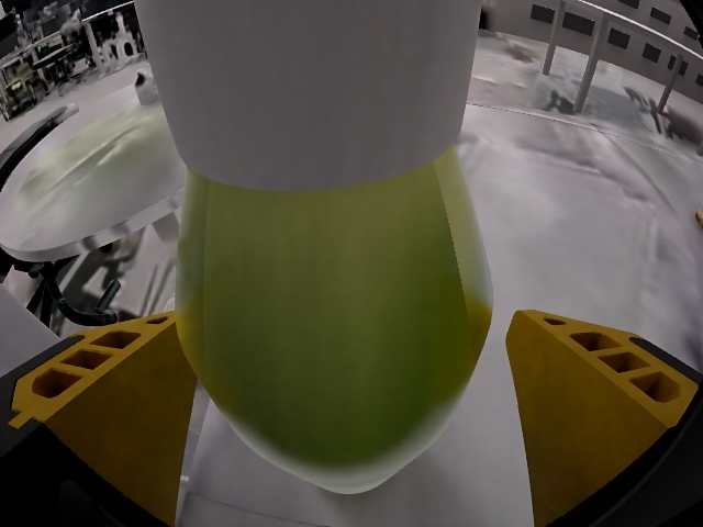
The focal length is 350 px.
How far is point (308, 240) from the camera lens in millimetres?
30

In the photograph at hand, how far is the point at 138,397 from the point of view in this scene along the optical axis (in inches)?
2.57

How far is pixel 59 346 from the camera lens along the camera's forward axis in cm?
6.2

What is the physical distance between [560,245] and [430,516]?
0.849ft

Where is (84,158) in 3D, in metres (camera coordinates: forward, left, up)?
(0.385, 0.386, 0.151)

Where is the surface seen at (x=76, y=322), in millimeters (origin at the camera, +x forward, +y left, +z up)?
(760, 775, -166)

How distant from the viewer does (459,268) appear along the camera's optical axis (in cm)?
3.8

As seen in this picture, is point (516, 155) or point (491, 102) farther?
point (491, 102)

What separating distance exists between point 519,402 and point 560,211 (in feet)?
0.999

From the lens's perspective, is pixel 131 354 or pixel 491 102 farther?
pixel 491 102

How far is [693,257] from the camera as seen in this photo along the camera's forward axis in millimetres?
279

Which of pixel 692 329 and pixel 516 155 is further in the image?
pixel 516 155

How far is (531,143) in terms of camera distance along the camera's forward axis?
40.7 cm

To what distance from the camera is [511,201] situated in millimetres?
329

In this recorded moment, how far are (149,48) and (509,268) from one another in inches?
11.60

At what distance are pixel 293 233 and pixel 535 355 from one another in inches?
3.14

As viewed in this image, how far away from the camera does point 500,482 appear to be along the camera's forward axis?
170 millimetres
